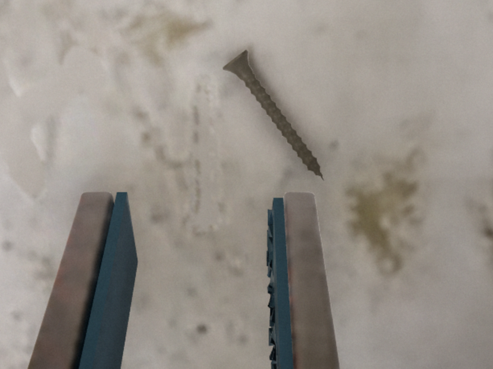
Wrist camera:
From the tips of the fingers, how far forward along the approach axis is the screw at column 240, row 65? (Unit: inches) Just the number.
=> 1.8
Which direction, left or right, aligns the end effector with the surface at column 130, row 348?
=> left
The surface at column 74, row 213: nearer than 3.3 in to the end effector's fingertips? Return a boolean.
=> true
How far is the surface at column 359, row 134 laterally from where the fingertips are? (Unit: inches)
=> right: 1.5
